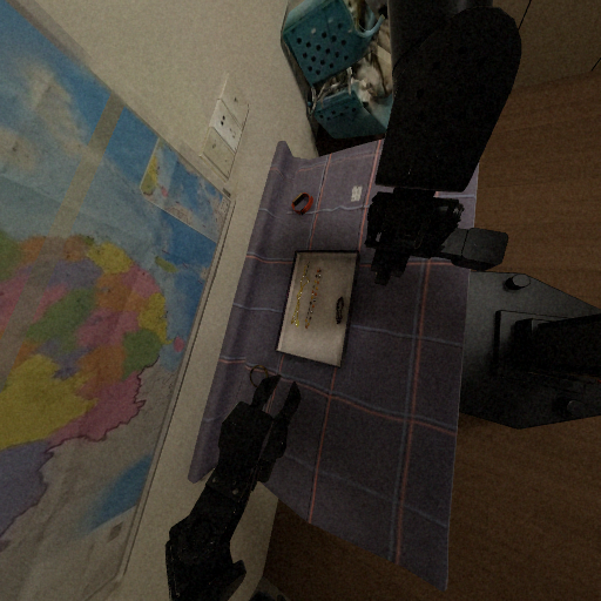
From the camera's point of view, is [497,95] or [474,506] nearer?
[497,95]

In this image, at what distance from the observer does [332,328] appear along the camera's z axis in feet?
1.734

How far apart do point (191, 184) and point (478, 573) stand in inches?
70.58

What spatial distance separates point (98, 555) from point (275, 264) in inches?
30.21

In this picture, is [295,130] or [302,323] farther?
[295,130]

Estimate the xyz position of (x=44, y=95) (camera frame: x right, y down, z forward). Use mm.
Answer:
(-363, -290, 275)

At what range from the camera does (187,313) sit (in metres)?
0.504

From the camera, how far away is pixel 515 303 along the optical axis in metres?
0.753

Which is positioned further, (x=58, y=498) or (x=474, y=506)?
(x=474, y=506)

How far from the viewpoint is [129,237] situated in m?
0.380

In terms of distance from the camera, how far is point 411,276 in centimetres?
48.3

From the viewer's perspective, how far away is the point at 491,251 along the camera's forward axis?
252mm

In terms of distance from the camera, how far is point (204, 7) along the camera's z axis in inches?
17.72

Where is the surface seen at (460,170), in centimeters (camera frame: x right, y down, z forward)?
(13.1, -10.6, 15.9)

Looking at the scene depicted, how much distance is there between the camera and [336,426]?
472 mm

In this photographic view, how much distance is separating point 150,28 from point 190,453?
98.4cm

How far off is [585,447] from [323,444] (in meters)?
1.169

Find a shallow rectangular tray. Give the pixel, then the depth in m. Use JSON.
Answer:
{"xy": [312, 345], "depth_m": 0.539}
